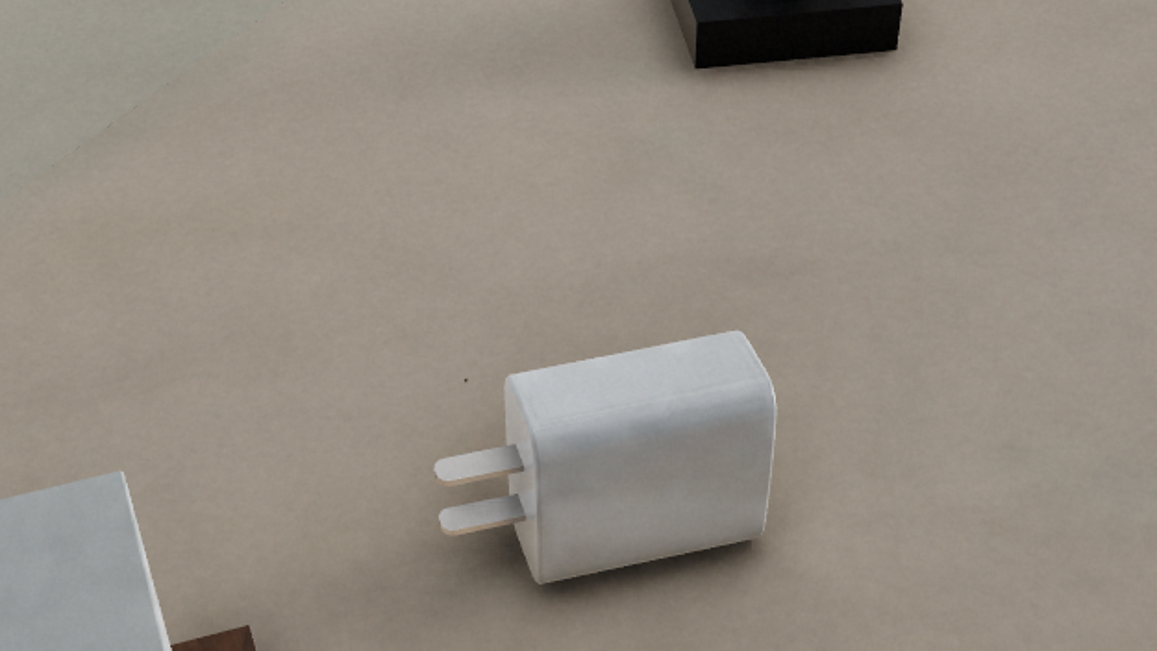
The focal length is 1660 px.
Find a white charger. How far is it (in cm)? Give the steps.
Position in the image: (708, 415)
Edge pixels: (587, 358), (628, 565)
Size in pixels = sqrt((628 - 587)**2 + (565 - 358)**2) = 211 px
Real size ~ 4.1 cm
Depth = focal length * real size / size in pixels = 1660 * 4.1 / 211 = 32.3 cm
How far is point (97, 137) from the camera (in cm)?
45.5
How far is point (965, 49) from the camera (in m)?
0.457
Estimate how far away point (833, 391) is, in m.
0.355
